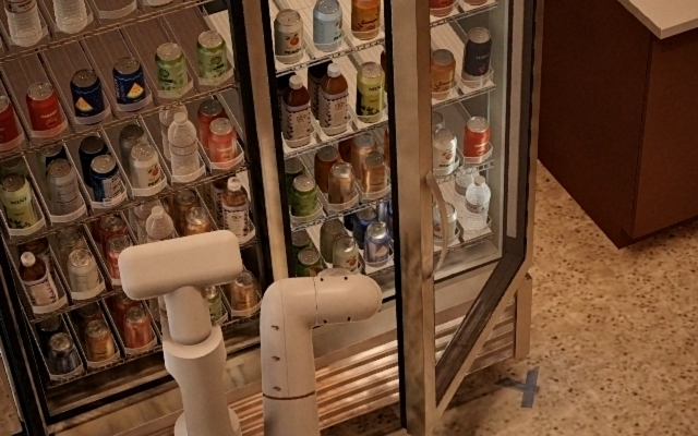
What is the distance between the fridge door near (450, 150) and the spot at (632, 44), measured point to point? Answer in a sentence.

The actual distance between the fridge door near (450, 150) and the spot at (632, 44) is close to 1.25 m.

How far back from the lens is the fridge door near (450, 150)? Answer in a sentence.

From the viewpoint of this photo, the fridge door near (450, 150) is 3.32 m away.

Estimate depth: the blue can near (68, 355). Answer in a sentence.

The camera sees the blue can near (68, 355) at a depth of 3.74 m.

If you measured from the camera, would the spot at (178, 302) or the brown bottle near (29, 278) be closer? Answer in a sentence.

Between the spot at (178, 302) and the brown bottle near (29, 278), the lens is nearest to the spot at (178, 302).

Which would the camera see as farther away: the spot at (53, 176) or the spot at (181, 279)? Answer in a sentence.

Of the spot at (53, 176) and the spot at (181, 279), the one with the larger depth is the spot at (53, 176).

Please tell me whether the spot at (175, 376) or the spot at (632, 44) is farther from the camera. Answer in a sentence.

Comparing how far the spot at (175, 376) and the spot at (632, 44) are from the camera, the farther is the spot at (632, 44).

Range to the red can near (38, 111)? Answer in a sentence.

The red can near (38, 111) is at a depth of 3.28 m.

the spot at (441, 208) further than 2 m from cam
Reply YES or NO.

YES.

